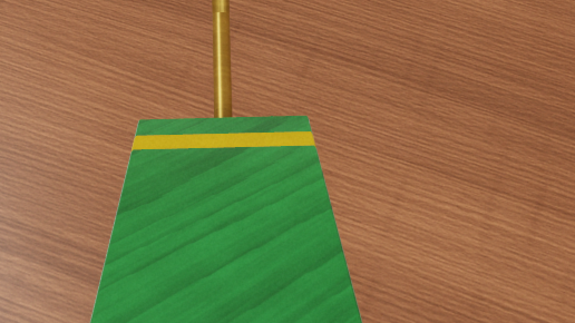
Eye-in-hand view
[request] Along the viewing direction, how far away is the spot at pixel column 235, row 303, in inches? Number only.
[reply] 3.7
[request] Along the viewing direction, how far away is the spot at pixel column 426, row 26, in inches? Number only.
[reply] 17.5
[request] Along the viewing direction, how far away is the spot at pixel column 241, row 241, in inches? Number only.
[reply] 4.2
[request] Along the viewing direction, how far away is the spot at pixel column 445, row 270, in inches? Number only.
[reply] 15.1
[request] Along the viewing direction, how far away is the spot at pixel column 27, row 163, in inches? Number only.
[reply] 15.9
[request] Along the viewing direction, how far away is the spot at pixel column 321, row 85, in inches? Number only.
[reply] 16.8
